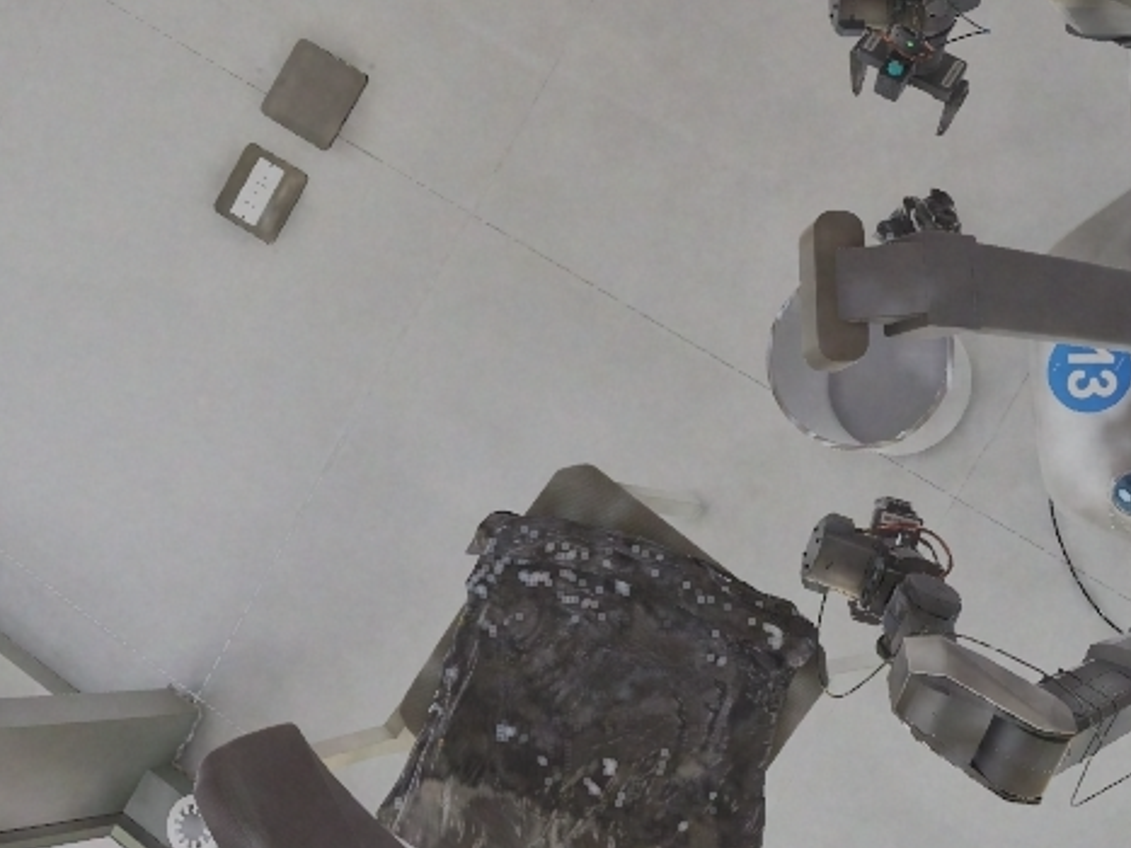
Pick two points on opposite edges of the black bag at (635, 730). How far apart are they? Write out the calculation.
Physical size: about 37.7 cm
Endpoints: (443, 664), (765, 775)
Apparent size = sqrt((765 - 443)^2 + (775 - 664)^2) = 341 px
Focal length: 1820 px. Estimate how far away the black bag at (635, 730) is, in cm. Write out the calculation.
Distance from the camera = focal length * physical size / apparent size = 1820 * 37.7 / 341 = 201.2 cm
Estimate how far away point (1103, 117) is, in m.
2.326
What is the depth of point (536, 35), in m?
2.589
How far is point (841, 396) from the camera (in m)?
2.377
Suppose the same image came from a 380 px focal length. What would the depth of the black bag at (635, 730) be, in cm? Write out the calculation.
Distance from the camera = focal length * physical size / apparent size = 380 * 37.7 / 341 = 42.0 cm
